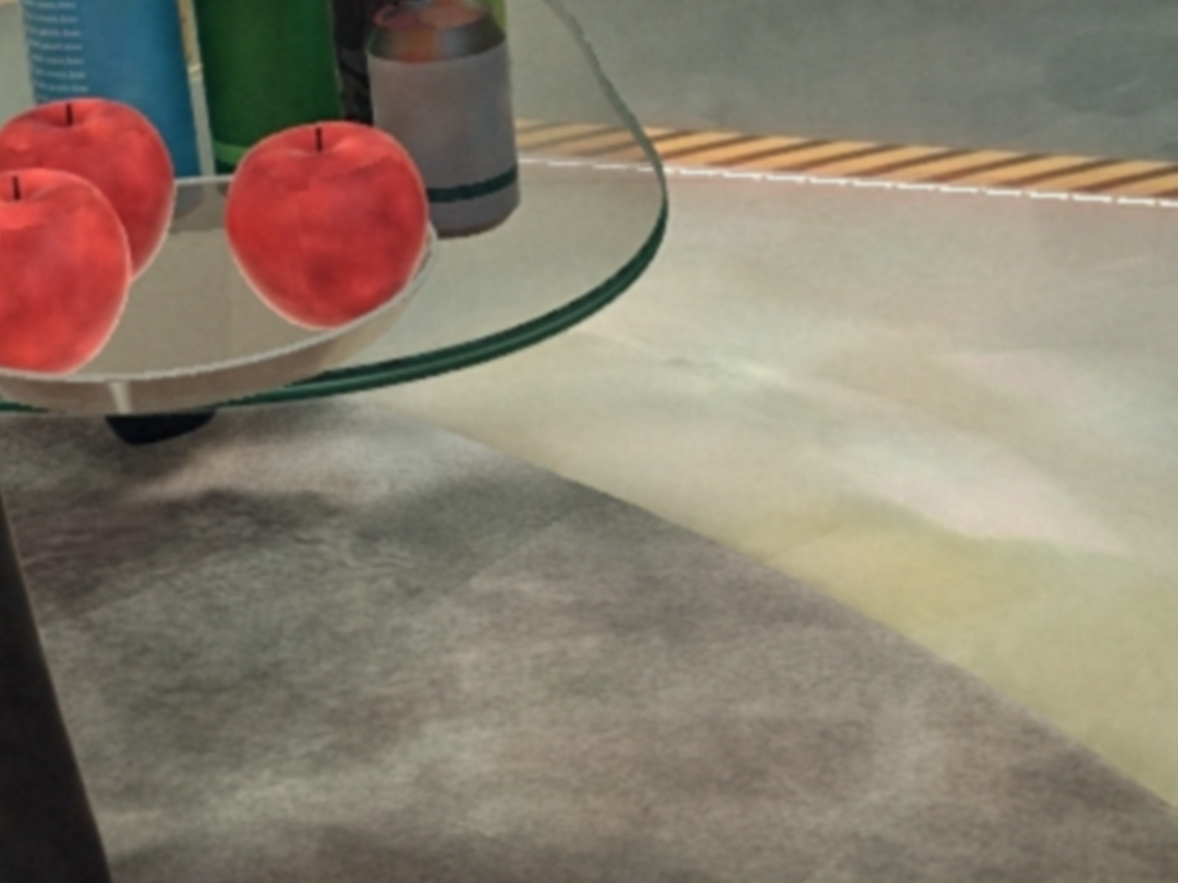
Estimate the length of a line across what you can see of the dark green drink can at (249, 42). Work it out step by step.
Real size: about 5.6 cm
Endpoints: (200, 49), (332, 31)
Size in the image = sqrt((332 - 200)^2 + (49 - 31)^2) = 133 px
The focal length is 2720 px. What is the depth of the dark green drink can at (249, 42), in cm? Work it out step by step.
Distance from the camera = focal length * real size / size in the image = 2720 * 5.6 / 133 = 114.5 cm
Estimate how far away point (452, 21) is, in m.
1.098
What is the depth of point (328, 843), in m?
1.415
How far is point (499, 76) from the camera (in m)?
1.100
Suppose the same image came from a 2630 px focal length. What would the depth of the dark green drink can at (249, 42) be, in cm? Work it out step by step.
Distance from the camera = focal length * real size / size in the image = 2630 * 5.6 / 133 = 110.7 cm
